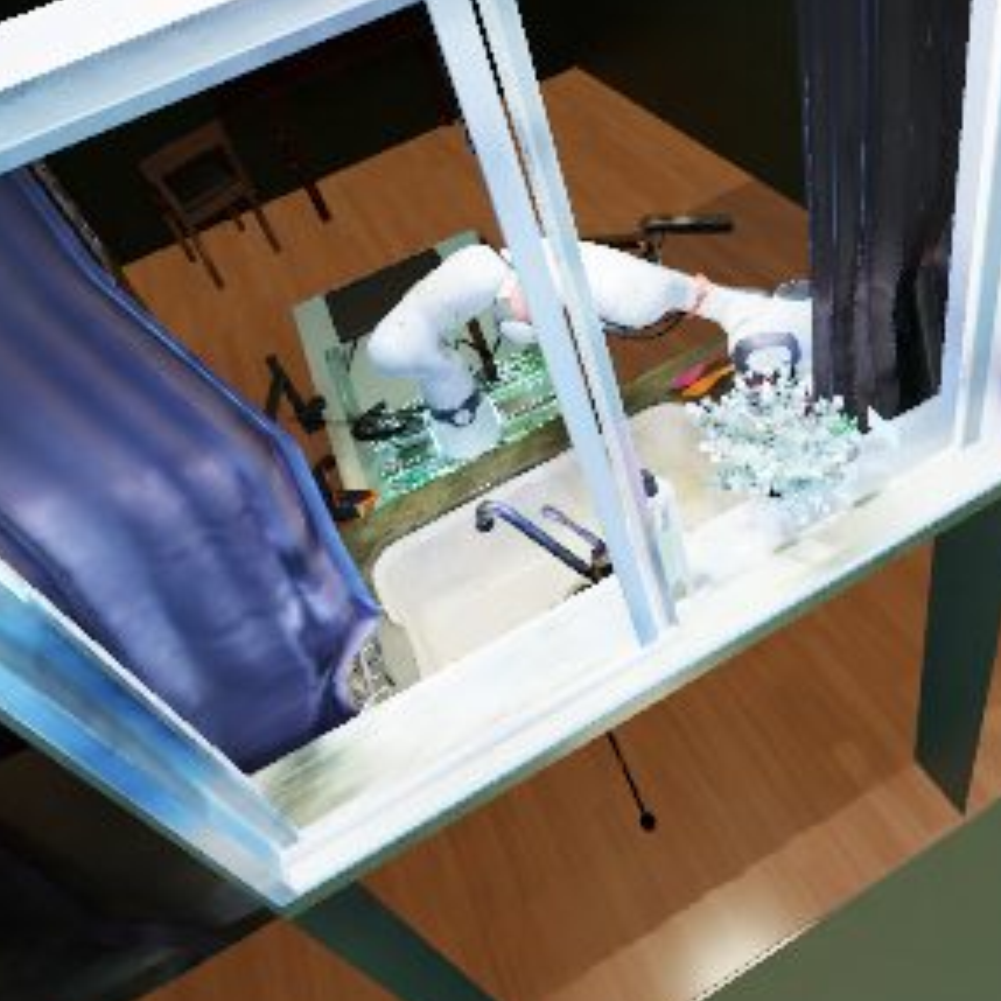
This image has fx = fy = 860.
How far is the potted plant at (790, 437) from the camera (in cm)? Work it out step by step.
Actual span ≈ 19.4 cm
Edges: (715, 489), (843, 401)
Span in the image = √((843 − 715)² + (489 − 401)²) = 155 px
Depth = focal length × actual span ÷ span in the image = 860 × 19.4 ÷ 155 = 107.6 cm
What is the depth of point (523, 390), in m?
2.056
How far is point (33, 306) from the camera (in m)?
0.701
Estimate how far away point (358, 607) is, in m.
1.070
